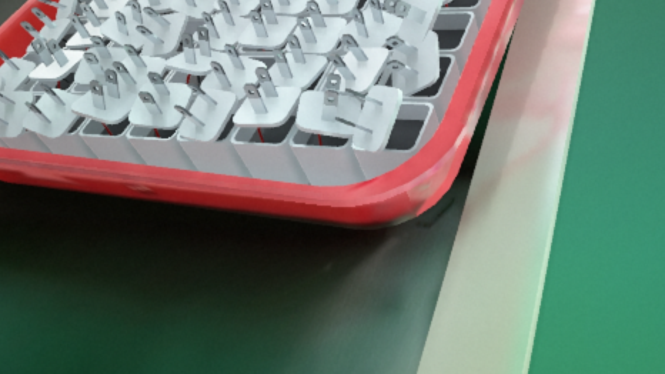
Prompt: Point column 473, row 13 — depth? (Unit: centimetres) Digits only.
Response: 35.7

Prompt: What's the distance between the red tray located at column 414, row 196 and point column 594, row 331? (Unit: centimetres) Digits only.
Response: 9.5

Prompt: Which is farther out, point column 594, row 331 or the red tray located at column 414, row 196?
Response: red tray located at column 414, row 196

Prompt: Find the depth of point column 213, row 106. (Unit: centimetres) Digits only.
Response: 36.1

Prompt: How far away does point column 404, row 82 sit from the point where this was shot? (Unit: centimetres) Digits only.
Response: 33.8

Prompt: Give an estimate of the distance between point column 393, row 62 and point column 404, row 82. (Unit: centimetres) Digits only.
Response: 1.8

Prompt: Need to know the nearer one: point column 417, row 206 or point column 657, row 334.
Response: point column 657, row 334

